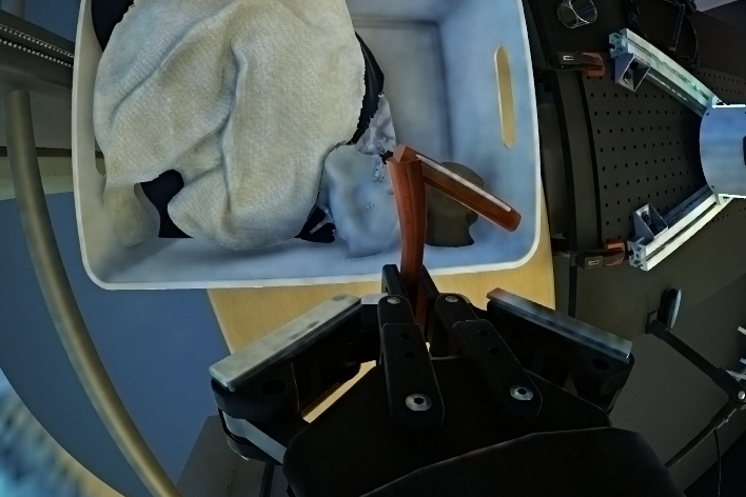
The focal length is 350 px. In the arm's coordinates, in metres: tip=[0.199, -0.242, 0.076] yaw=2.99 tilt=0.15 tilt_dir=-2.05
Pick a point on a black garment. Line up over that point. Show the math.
Black garment: pixel (106, 14)
Going straight down, the gripper lands at: (371, 239)
Offset right in the image ~ -0.227 m
Offset up in the image ~ 0.207 m
Image right, in the arm's axes = (cos(yaw), sin(yaw)) = (cos(2.99), sin(2.99)) = (-0.989, 0.151)
Image up, in the arm's axes = (-sin(yaw), cos(yaw)) = (-0.151, -0.989)
Move = offset right * image right + offset up * image up = -0.227 * (-0.989, 0.151) + 0.207 * (-0.151, -0.989) = (0.193, -0.239) m
New position = tip + move = (0.199, -0.242) + (0.193, -0.239) = (0.392, -0.481) m
Distance to move = sqrt(0.193**2 + (-0.239)**2) = 0.307 m
Lined up before the move (within 0.02 m)? 0.307 >= 0.02, so no
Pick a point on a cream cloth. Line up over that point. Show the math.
Cream cloth: pixel (224, 41)
Going straight down, the gripper lands at: (371, 239)
Offset right in the image ~ -0.116 m
Offset up in the image ~ 0.161 m
Image right, in the arm's axes = (cos(yaw), sin(yaw)) = (cos(2.99), sin(2.99)) = (-0.989, 0.151)
Image up, in the arm's axes = (-sin(yaw), cos(yaw)) = (-0.151, -0.989)
Move = offset right * image right + offset up * image up = -0.116 * (-0.989, 0.151) + 0.161 * (-0.151, -0.989) = (0.090, -0.177) m
New position = tip + move = (0.199, -0.242) + (0.090, -0.177) = (0.289, -0.419) m
Distance to move = sqrt(0.090**2 + (-0.177)**2) = 0.199 m
Lined up before the move (within 0.02 m)? 0.199 >= 0.02, so no
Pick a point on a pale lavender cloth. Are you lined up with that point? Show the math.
Pale lavender cloth: pixel (373, 139)
Going straight down, the gripper lands at: (371, 239)
Offset right in the image ~ 0.011 m
Offset up in the image ~ 0.093 m
Image right, in the arm's axes = (cos(yaw), sin(yaw)) = (cos(2.99), sin(2.99)) = (-0.989, 0.151)
Image up, in the arm's axes = (-sin(yaw), cos(yaw)) = (-0.151, -0.989)
Move = offset right * image right + offset up * image up = 0.011 * (-0.989, 0.151) + 0.093 * (-0.151, -0.989) = (-0.025, -0.090) m
New position = tip + move = (0.199, -0.242) + (-0.025, -0.090) = (0.174, -0.332) m
Distance to move = sqrt((-0.025)**2 + (-0.090)**2) = 0.093 m
Lined up (within 0.02 m)? 0.093 >= 0.02, so no
